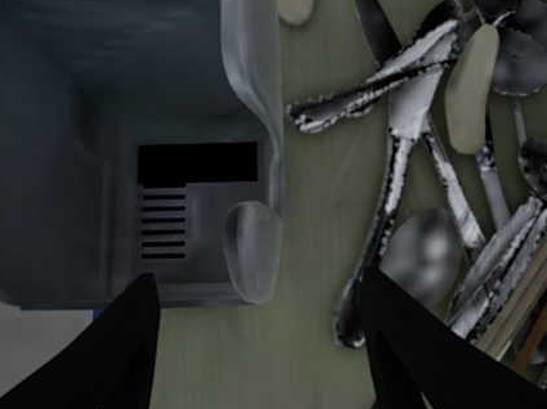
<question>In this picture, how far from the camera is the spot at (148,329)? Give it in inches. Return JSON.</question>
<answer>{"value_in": 4.0}</answer>
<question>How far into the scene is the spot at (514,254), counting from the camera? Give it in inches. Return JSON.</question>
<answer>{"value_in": 9.4}</answer>
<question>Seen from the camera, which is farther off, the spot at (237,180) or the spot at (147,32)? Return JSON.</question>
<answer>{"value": "spot at (237,180)"}</answer>
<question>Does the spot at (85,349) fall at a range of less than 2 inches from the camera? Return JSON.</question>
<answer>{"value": false}</answer>
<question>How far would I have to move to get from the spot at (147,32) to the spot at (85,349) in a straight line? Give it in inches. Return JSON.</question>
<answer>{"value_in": 3.9}</answer>
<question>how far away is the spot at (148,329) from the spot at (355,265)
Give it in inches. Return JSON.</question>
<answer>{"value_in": 6.5}</answer>
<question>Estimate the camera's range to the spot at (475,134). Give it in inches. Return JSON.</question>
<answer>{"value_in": 9.7}</answer>
